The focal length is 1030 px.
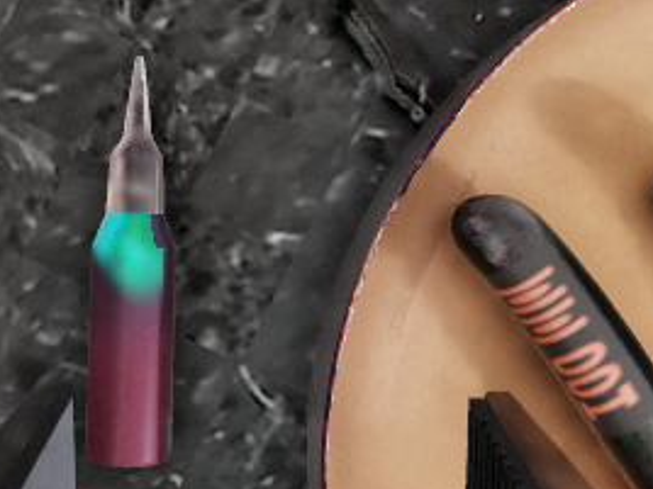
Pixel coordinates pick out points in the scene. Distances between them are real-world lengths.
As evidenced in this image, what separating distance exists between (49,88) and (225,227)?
0.049 m

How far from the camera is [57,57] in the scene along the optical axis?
221mm

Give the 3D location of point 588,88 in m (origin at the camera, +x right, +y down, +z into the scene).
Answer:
(0.057, -0.034, 0.228)

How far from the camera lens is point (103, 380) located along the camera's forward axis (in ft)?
0.673

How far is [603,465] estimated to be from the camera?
0.753 ft

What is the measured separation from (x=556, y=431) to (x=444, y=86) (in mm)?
80

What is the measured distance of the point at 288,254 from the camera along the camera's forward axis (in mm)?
225

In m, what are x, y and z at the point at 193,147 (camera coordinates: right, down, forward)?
(-0.029, -0.021, 0.223)

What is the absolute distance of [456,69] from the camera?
22.8 cm

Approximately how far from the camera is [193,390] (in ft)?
0.734

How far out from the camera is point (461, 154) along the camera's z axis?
225mm

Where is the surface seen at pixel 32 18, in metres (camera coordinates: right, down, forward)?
(-0.064, -0.050, 0.220)

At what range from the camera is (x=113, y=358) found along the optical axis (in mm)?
204

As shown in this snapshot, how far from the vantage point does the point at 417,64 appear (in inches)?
8.94

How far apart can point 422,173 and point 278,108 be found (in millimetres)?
35
